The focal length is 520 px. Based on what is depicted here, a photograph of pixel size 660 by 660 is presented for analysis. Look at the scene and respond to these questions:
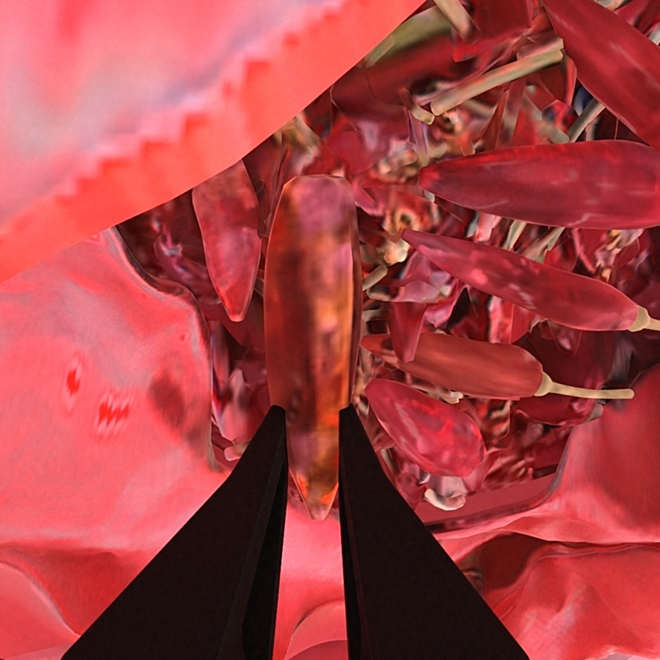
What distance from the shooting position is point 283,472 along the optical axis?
0.125m

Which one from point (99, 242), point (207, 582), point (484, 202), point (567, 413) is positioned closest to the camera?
point (207, 582)

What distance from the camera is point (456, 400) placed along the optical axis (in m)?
0.225

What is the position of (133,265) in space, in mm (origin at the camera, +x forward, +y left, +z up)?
(146, 55, 18)

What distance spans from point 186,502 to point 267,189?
10.8 centimetres

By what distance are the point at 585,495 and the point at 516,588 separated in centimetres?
8.0

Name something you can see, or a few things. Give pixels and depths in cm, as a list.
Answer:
- mottled orange chili (312, 356): 11.7 cm
- pinkish red chili (238, 262): 16.0 cm

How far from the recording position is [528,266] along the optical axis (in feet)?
0.596

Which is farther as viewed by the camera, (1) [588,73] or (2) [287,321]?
(1) [588,73]

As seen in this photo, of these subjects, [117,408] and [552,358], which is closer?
[117,408]

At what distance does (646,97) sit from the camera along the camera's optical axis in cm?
15.8

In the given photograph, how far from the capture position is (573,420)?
0.764 feet

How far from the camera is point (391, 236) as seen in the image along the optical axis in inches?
7.06

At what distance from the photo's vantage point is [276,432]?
0.378ft

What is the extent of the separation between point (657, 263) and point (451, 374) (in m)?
0.127

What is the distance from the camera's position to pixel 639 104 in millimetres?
160

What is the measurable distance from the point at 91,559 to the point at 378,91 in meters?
0.174

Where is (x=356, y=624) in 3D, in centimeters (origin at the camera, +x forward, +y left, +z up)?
(11.0, -0.6, -6.2)
